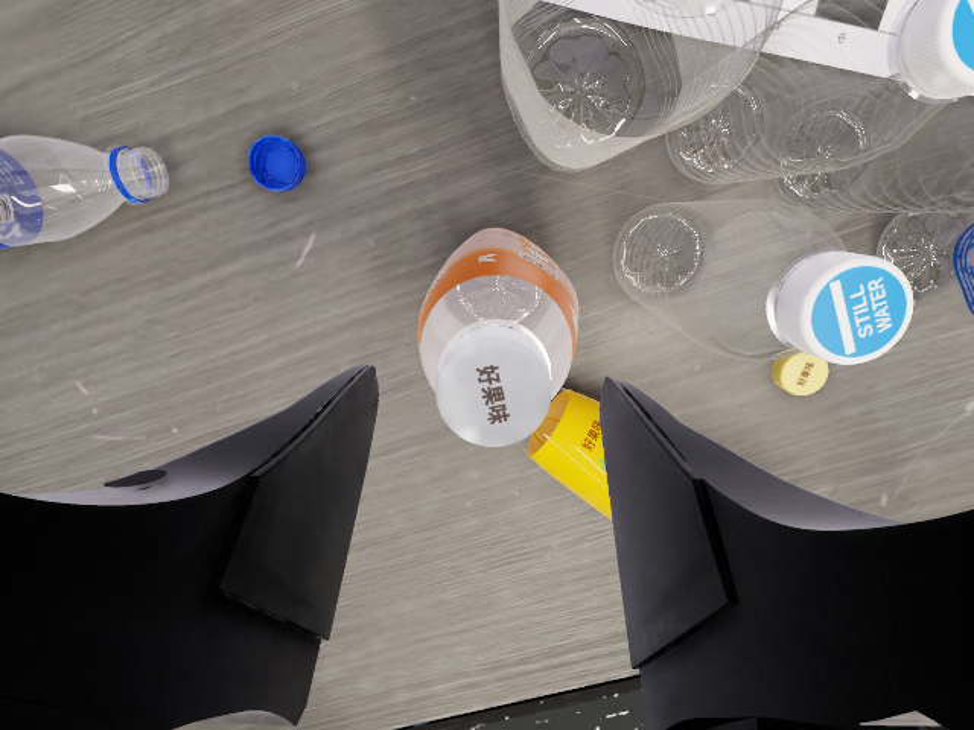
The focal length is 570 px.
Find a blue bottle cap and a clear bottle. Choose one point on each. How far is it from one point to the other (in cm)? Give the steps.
Blue bottle cap: at (273, 155), depth ≈ 34.0 cm
Clear bottle: at (746, 266), depth ≈ 18.5 cm
Gap in the image plane ≈ 23.3 cm
Depth gap = 34.0 − 18.5 = 15.5 cm
Straight-line distance = √(gap in the image plane² + depth gap²) = √(23.3² + 15.5²) = 28.0 cm
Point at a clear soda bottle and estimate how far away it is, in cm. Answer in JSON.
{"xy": [90, 184], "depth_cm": 30.6}
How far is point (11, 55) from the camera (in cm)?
33.1
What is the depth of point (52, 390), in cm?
38.6
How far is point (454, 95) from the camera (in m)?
0.329
